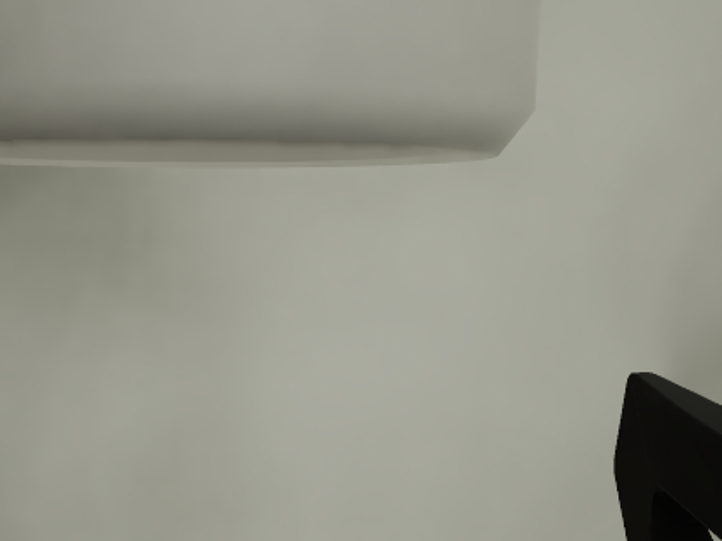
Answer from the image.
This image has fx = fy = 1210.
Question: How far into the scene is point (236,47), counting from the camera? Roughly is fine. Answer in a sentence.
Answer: Its depth is about 0.10 metres.

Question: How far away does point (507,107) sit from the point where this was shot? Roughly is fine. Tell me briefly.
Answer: Looks like 0.13 metres.

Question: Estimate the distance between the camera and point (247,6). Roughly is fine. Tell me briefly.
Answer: Roughly 0.10 metres from the viewpoint.

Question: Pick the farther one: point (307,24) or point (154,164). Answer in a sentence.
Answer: Point (154,164) is deeper.

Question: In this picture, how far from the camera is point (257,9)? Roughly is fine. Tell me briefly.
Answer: Close to 0.11 metres.

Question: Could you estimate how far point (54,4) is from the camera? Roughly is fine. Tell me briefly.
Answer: Approximately 0.10 metres.

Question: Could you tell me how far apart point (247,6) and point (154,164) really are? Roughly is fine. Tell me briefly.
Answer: Roughly 0.08 metres in a straight line.

